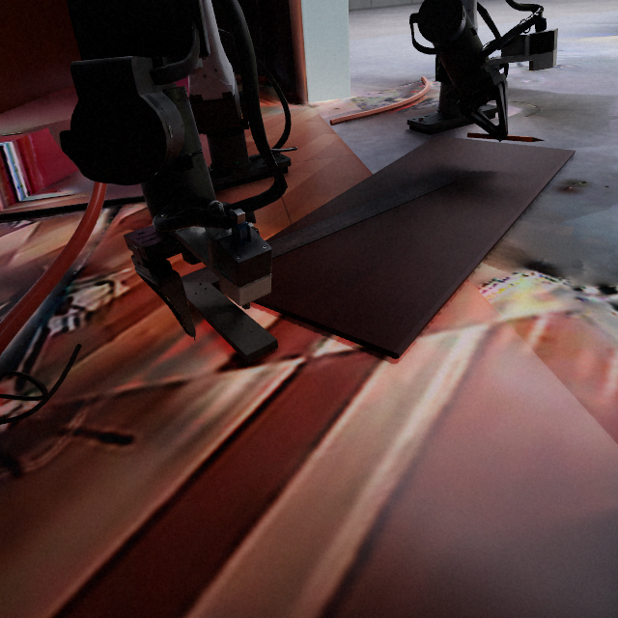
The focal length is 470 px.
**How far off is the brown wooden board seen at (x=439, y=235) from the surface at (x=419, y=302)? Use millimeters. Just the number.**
148

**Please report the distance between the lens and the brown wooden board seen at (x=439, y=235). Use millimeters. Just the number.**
563

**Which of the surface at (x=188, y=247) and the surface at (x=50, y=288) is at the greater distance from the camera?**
surface at (x=50, y=288)

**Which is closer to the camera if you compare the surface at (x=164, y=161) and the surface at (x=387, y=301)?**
surface at (x=164, y=161)

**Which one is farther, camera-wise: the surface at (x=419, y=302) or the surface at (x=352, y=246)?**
surface at (x=352, y=246)

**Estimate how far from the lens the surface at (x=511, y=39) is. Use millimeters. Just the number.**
624

